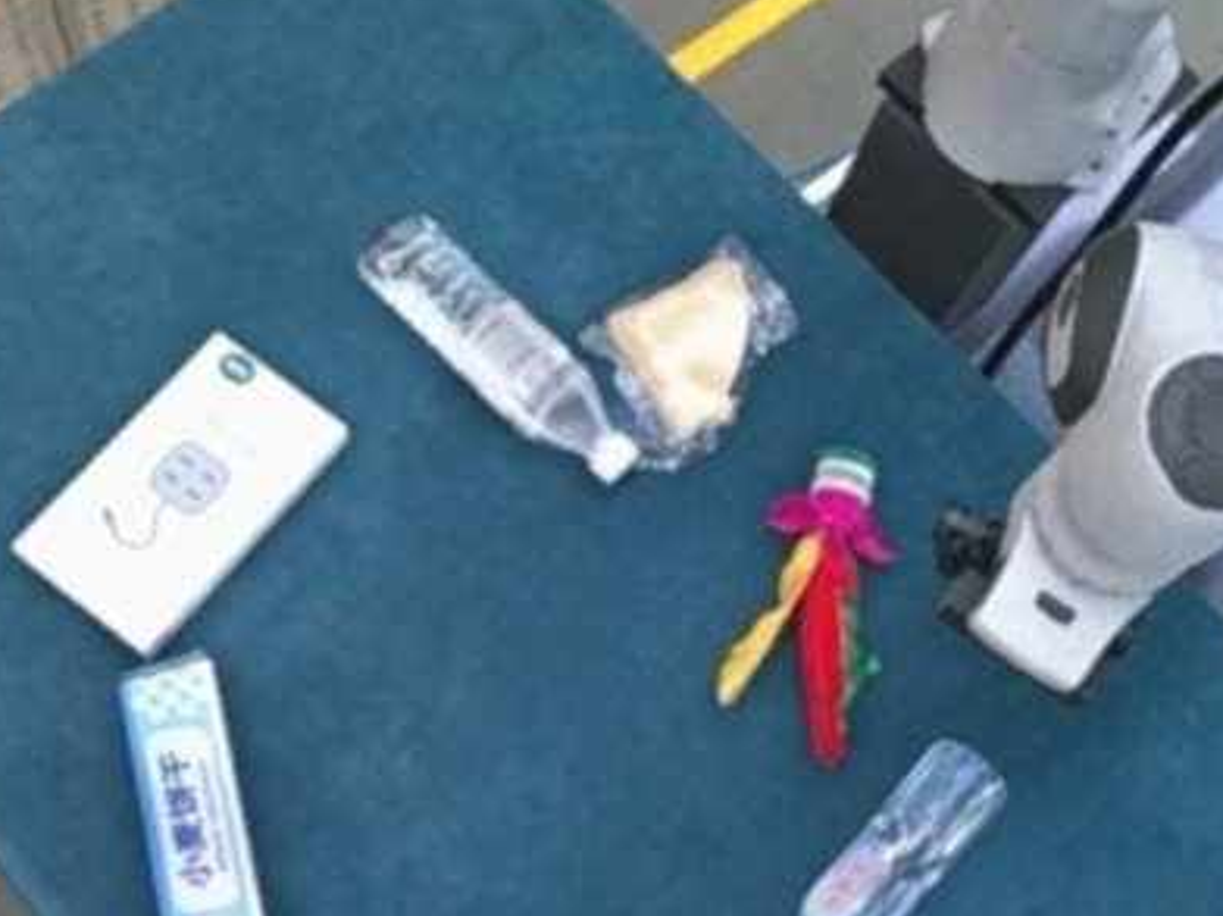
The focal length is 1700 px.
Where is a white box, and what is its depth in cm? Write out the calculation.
Location: (192, 486)
Edge pixels: (81, 602), (282, 381)
Apparent size = sqrt((282 - 81)^2 + (602 - 381)^2) = 299 px
Physical size: about 19.1 cm
Distance = focal length * physical size / apparent size = 1700 * 19.1 / 299 = 108.6 cm
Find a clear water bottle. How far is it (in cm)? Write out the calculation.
Location: (514, 348)
Edge pixels: (378, 226), (602, 450)
Apparent size = sqrt((602 - 378)^2 + (450 - 226)^2) = 317 px
Physical size: about 21.4 cm
Distance = focal length * physical size / apparent size = 1700 * 21.4 / 317 = 114.8 cm
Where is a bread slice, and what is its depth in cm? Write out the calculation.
Location: (711, 304)
Edge pixels: (650, 287), (734, 421)
Apparent size = sqrt((734 - 650)^2 + (421 - 287)^2) = 158 px
Physical size: about 11.2 cm
Distance = focal length * physical size / apparent size = 1700 * 11.2 / 158 = 120.5 cm
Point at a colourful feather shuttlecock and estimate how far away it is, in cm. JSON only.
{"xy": [833, 626], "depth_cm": 113.1}
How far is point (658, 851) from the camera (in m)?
1.08
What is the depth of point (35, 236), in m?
1.18
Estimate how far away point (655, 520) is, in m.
1.16
